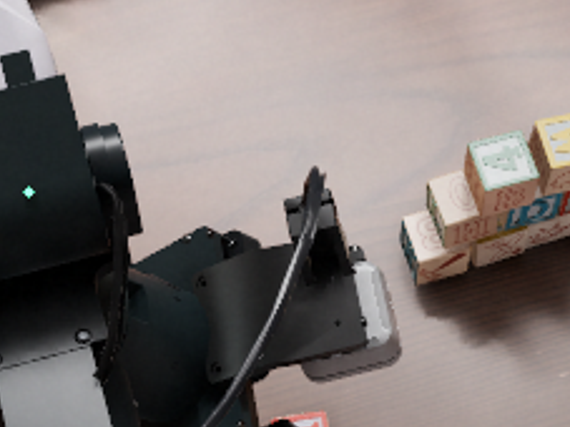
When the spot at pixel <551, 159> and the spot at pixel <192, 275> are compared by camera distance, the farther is the spot at pixel <551, 159>.
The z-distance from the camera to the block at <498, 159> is 90.6 centimetres.
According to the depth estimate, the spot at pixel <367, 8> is 105.5 centimetres from the camera.
